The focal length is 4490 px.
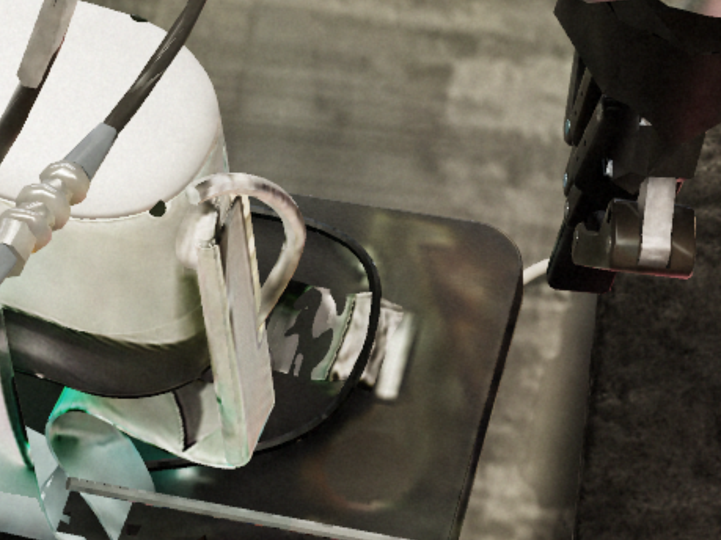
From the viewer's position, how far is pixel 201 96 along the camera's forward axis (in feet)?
4.714

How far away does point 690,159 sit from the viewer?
4.609 feet

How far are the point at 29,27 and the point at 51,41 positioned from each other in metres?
0.453

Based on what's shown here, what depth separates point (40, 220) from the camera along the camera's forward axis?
3.876 feet

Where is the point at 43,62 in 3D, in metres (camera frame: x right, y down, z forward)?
(-0.071, -0.046, 1.002)

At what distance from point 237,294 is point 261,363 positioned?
0.051 meters

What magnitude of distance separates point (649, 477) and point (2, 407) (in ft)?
0.854

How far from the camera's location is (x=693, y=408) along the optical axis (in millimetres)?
1634

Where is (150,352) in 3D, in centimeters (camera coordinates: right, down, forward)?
(-6.9, 2.7, 146.2)

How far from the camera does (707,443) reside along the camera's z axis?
1627mm

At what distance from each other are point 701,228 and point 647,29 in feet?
1.052

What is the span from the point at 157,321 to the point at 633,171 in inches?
6.49

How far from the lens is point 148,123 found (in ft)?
4.665

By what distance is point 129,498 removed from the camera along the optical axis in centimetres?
154.2

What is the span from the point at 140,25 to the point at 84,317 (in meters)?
0.096

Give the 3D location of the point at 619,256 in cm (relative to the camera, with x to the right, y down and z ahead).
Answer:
(8.1, -0.4, 140.6)

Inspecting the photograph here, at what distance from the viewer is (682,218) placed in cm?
141.4

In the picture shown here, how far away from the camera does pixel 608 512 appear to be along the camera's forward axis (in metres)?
1.609
